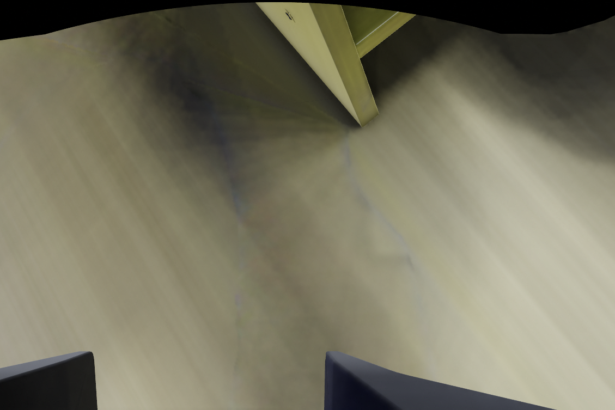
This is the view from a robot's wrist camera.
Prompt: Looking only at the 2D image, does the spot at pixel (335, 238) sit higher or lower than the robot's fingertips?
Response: In the 2D image, the spot at pixel (335, 238) appears higher than the robot's fingertips.

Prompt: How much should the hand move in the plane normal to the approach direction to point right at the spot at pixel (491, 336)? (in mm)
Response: Go 91mm to the right and 48mm down.

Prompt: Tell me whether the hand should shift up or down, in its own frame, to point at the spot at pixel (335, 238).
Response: Move down.

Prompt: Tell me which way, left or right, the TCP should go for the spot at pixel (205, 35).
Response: left

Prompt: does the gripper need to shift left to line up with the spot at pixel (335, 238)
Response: no

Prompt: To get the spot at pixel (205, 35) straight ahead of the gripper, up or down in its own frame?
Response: Move the gripper up.

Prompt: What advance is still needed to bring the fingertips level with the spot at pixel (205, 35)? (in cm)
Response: Around 22.1cm to go.

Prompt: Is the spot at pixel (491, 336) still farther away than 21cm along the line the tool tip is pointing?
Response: no

